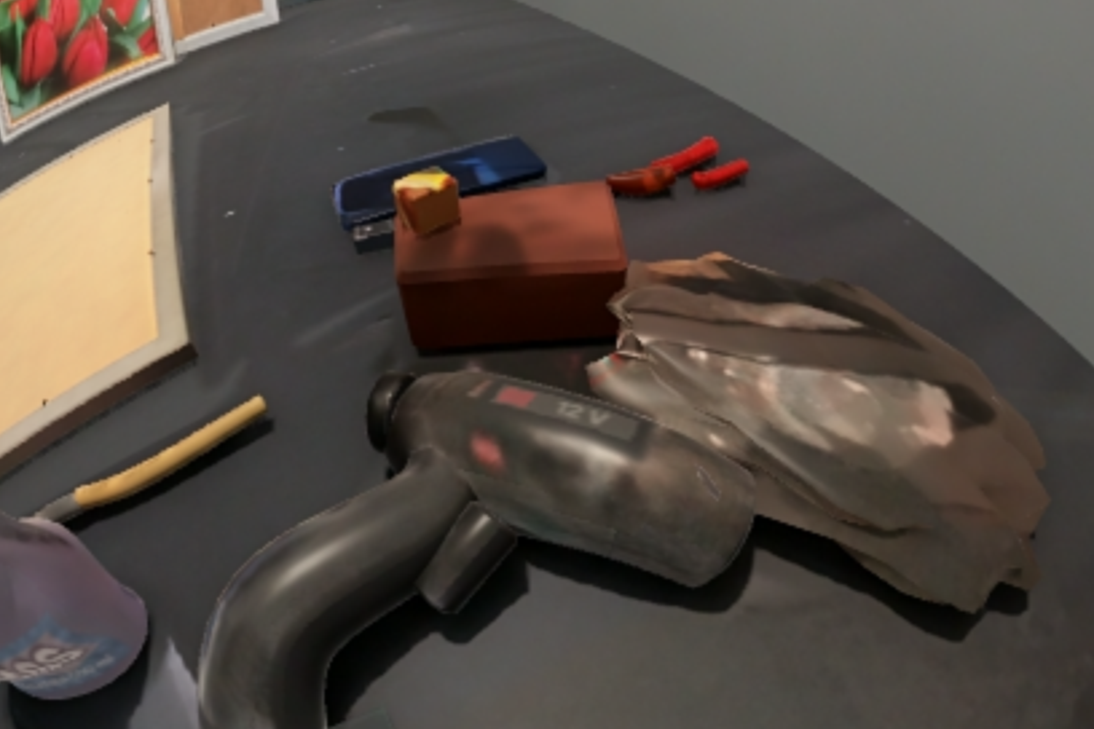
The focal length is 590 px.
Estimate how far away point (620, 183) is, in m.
0.386
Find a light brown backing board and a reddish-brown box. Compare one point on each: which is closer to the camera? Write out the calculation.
Light brown backing board: at (65, 245), depth: about 31.3 cm
Reddish-brown box: at (513, 250), depth: about 27.2 cm
Compare the depths: 27.2 < 31.3
Answer: reddish-brown box
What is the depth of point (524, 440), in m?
0.202
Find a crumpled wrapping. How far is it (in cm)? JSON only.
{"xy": [746, 339], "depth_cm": 26.3}
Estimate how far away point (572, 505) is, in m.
0.198
